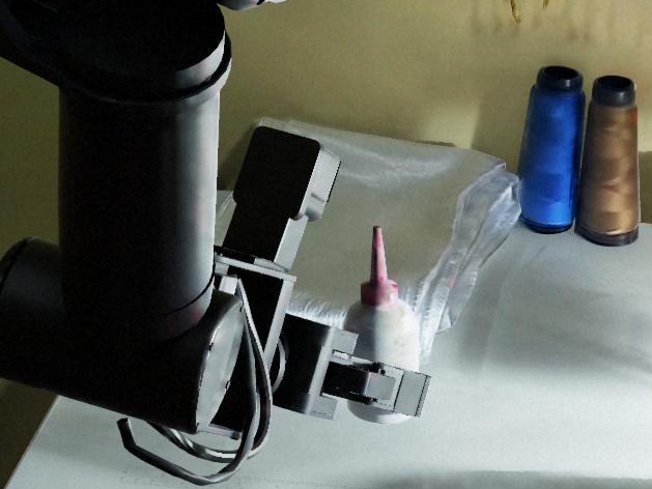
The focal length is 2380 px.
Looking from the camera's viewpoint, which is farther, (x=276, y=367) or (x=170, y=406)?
(x=276, y=367)

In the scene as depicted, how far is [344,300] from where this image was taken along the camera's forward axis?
5.570ft

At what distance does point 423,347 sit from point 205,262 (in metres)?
0.52

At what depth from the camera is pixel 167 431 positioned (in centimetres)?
129.1

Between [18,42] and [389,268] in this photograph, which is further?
[389,268]

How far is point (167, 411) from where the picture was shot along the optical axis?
1201 mm

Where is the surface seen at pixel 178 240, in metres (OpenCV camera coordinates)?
(-0.070, -0.002, 1.141)

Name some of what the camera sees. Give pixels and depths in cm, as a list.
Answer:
- blue thread cone (554, 110): 184.6 cm
- brown thread cone (603, 183): 185.0 cm

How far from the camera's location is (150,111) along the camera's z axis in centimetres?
107.3

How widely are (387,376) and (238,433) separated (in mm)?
117

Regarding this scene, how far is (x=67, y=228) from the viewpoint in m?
1.15

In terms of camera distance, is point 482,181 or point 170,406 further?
point 482,181

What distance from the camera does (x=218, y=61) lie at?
1091 millimetres

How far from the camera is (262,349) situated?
1364mm

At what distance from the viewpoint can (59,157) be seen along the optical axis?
113.4 centimetres

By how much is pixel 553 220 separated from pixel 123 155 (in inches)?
32.80

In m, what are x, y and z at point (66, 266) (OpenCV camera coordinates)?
(-0.127, 0.011, 1.168)
